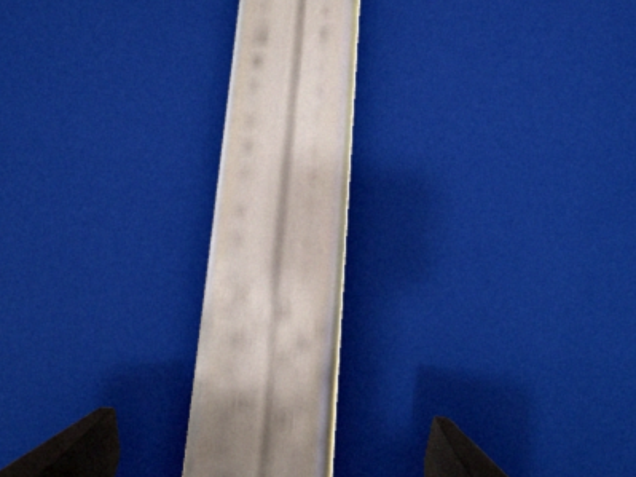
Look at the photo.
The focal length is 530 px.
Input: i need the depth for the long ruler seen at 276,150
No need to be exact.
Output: About 0.15 m.
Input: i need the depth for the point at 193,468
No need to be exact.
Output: About 0.13 m.
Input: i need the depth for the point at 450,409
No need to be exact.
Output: About 0.14 m.
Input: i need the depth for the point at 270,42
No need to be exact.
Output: About 0.16 m.
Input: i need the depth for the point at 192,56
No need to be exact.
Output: About 0.17 m.
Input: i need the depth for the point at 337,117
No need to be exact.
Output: About 0.16 m.
